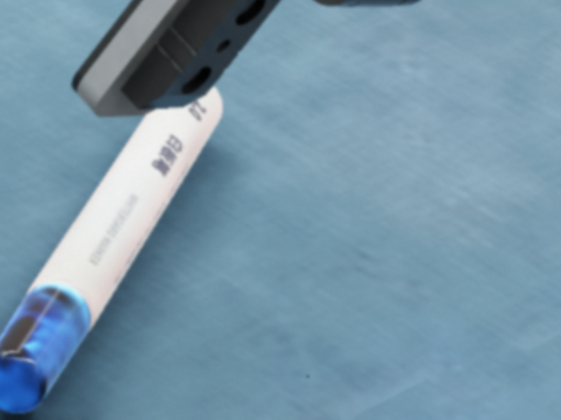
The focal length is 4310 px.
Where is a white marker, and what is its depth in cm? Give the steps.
Position in the image: (127, 200)
Endpoints: (104, 177), (160, 215)
Size in the image = √((160 - 104)² + (215 - 177)²) = 68 px
True size ≈ 1.5 cm
Depth = focal length × true size / size in the image = 4310 × 1.5 / 68 = 95.1 cm
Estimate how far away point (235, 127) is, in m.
1.00
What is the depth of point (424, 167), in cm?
100.8
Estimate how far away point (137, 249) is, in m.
0.92
